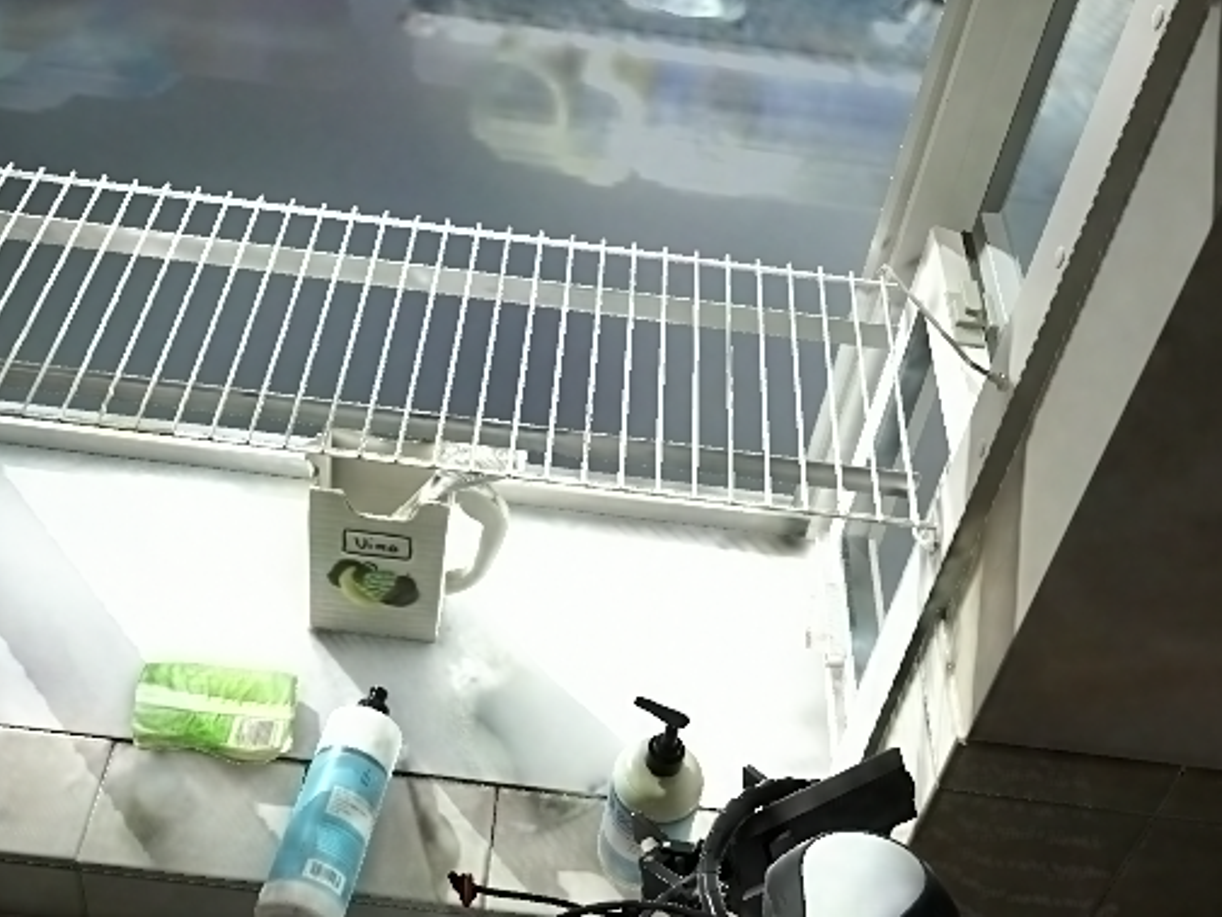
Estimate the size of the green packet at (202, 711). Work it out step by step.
Physical span ≈ 12.8 cm
Endpoints: (135, 705), (292, 720)
Span in the image = √((292 - 135)² + (720 - 705)²) = 158 px
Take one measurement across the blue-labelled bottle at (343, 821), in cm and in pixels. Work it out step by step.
Physical span ≈ 6.0 cm
Endpoints: (295, 806), (372, 831)
Span in the image = √((372 - 295)² + (831 - 806)²) = 81 px
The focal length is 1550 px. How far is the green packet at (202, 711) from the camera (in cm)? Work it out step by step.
Distance = focal length × physical span / span in the image = 1550 × 12.8 / 158 = 125.6 cm
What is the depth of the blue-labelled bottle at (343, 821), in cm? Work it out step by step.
Distance = focal length × physical span / span in the image = 1550 × 6.0 / 81 = 114.8 cm
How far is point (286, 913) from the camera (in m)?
1.10
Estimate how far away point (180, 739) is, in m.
1.23
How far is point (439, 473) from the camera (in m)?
1.20
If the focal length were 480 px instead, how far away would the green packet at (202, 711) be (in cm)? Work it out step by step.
Distance = focal length × physical span / span in the image = 480 × 12.8 / 158 = 38.9 cm
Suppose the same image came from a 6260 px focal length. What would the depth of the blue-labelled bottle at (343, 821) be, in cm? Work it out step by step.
Distance = focal length × physical span / span in the image = 6260 × 6.0 / 81 = 463.7 cm
